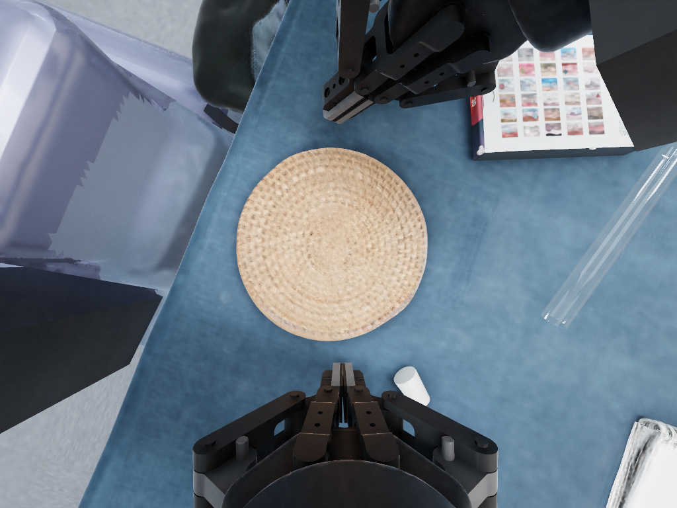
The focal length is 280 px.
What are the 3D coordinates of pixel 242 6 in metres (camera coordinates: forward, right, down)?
(0.444, -0.150, -0.387)

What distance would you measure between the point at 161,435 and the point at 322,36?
0.353 m

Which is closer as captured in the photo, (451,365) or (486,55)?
(486,55)

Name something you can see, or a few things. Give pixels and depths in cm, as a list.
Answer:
- brown round woven trivet (344, 238): 23.2 cm
- glass test tube (607, 245): 23.7 cm

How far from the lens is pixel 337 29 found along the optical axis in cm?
15.1

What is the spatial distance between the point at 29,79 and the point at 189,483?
1.066 ft

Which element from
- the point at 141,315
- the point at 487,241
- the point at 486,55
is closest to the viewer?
the point at 486,55

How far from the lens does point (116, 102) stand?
0.270 metres

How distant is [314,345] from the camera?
0.234 m

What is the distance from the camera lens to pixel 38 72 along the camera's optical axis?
0.679 ft

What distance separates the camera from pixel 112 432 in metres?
0.221

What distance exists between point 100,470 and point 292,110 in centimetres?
32.4

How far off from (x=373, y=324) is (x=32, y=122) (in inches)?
11.81

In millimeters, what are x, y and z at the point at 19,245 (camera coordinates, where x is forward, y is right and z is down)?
(230, -260, -7)

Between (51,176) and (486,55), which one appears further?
(51,176)

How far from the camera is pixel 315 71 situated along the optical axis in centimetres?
24.2

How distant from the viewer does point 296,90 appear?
0.788 feet

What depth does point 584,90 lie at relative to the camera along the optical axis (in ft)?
0.783
